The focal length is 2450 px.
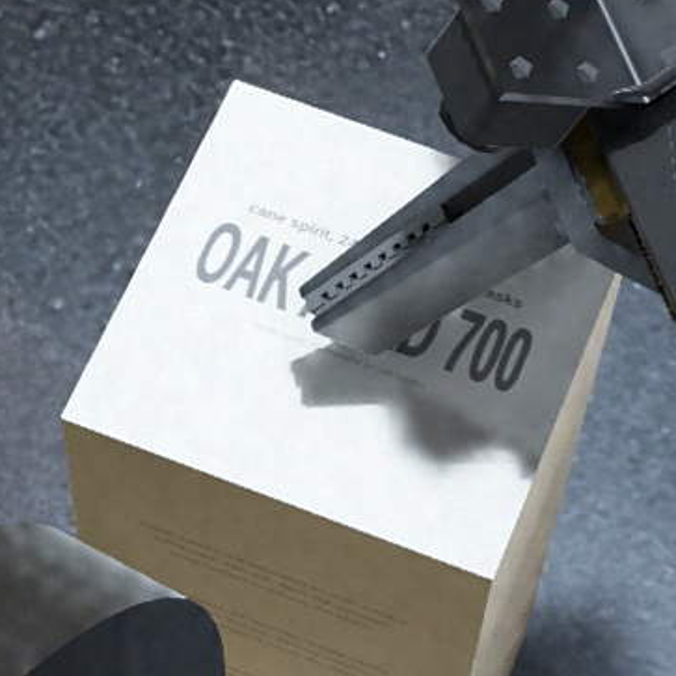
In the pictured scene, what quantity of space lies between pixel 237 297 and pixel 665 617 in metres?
0.288

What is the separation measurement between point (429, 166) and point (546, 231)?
70mm

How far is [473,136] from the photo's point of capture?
46.6 cm

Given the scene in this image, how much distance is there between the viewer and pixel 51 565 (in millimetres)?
212

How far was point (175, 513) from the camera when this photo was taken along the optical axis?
1.830 ft

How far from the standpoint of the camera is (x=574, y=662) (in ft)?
2.571

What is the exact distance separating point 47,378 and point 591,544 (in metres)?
0.191

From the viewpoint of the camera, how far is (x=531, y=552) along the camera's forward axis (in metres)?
0.641

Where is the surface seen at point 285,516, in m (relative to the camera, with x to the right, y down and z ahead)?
(-0.011, 0.039, 0.537)

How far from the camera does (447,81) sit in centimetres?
47.1

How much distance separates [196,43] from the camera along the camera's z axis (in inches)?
35.39

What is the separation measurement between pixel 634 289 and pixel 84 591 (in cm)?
65.8

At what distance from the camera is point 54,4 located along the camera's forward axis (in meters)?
0.905

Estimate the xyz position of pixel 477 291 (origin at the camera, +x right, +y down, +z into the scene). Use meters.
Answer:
(0.030, -0.010, 0.527)

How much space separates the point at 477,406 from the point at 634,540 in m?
0.275

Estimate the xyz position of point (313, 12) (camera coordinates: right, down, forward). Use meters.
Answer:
(-0.009, -0.121, 0.908)

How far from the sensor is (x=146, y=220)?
2.822ft
